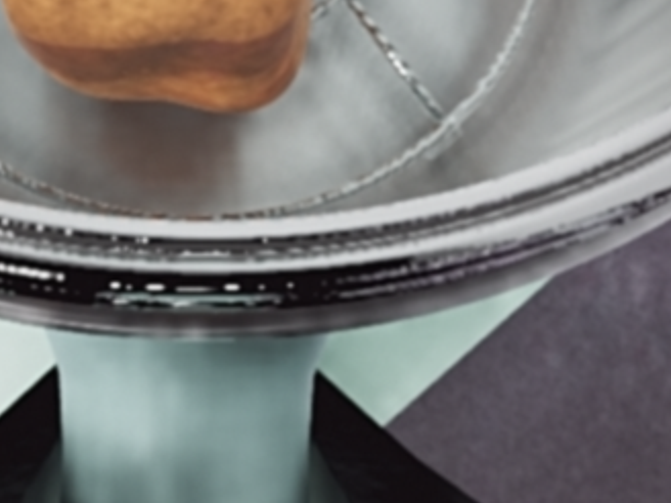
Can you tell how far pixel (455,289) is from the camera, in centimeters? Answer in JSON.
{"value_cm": 6.9}
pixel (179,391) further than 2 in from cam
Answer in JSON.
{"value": true}
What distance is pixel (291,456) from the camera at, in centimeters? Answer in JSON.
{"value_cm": 8.8}
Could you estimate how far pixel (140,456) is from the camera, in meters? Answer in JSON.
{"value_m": 0.081}
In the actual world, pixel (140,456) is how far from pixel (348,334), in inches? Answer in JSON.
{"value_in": 3.2}
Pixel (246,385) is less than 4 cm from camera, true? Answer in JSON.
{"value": false}
